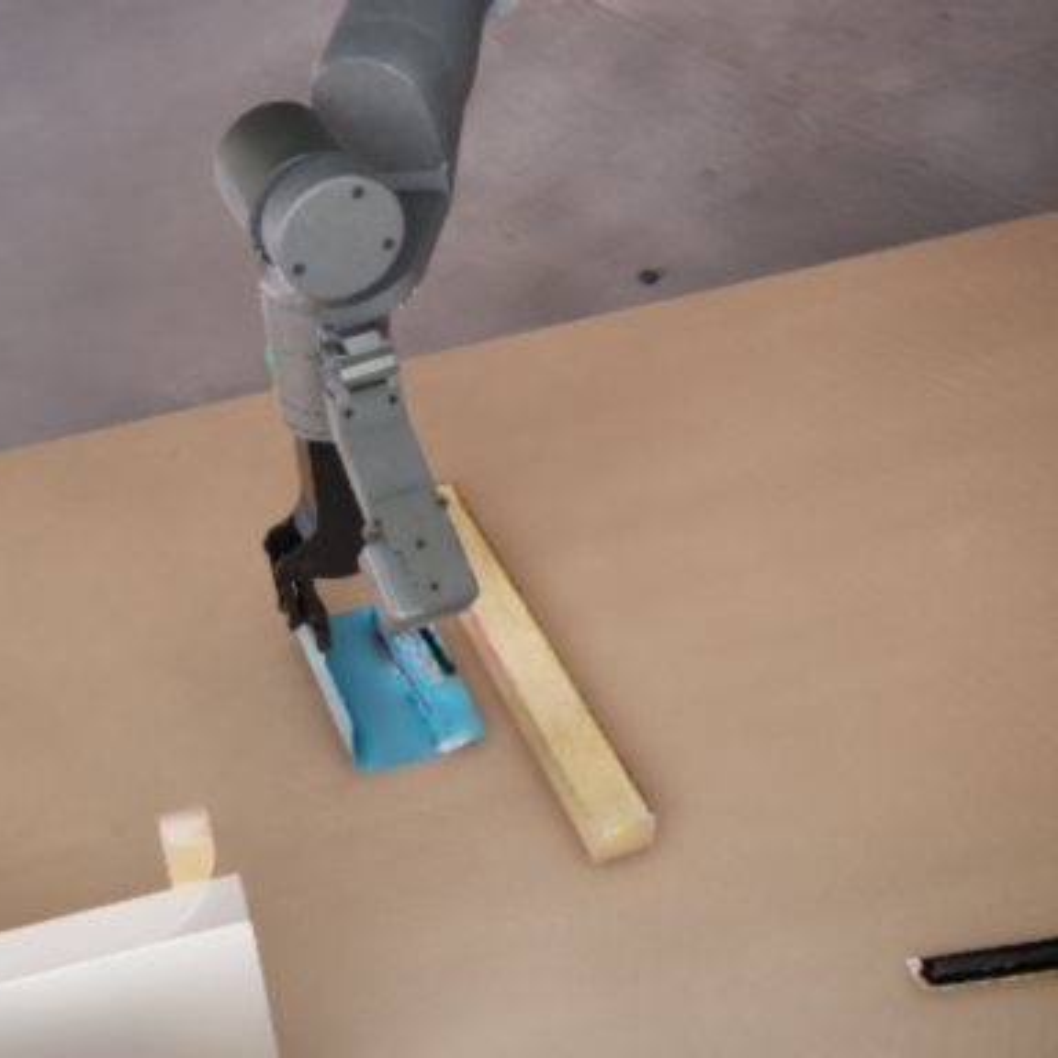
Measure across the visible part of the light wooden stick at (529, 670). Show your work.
Real size ~ 4.0 cm
Opposite edges: (499, 688), (559, 654)
Apparent size = sqrt((559 - 499)**2 + (688 - 654)**2) = 69 px
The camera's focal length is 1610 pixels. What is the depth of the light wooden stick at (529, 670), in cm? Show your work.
Distance from the camera = focal length * real size / apparent size = 1610 * 4.0 / 69 = 93.3 cm
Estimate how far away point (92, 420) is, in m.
2.234
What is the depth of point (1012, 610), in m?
0.948
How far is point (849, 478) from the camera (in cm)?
102.5
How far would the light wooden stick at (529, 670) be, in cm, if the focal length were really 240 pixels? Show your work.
Distance from the camera = focal length * real size / apparent size = 240 * 4.0 / 69 = 13.9 cm
